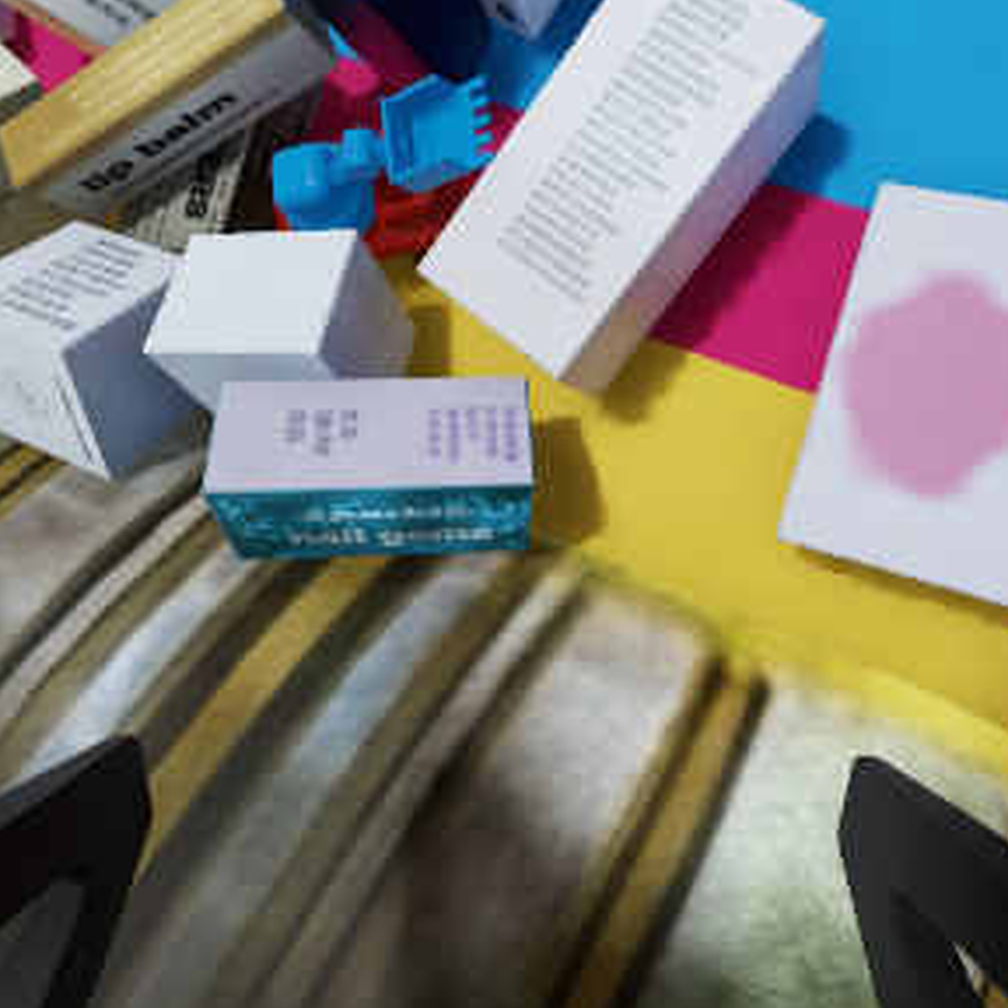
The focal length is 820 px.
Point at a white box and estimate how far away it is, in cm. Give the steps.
Position in the image: (99, 407)
Edge pixels: (36, 241), (143, 454)
Size in the image = sqrt((143 - 36)^2 + (454 - 241)^2) = 238 px
Real size ≈ 5.7 cm
Distance from the camera = focal length * real size / size in the image = 820 * 5.7 / 238 = 19.6 cm
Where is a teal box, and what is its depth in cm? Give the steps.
Position in the image: (306, 463)
Edge pixels: (206, 472), (534, 463)
Size in the image = sqrt((534 - 206)^2 + (472 - 463)^2) = 328 px
Real size ≈ 6.6 cm
Distance from the camera = focal length * real size / size in the image = 820 * 6.6 / 328 = 16.5 cm
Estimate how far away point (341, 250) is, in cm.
18.1
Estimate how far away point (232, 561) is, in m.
0.186
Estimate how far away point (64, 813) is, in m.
0.085
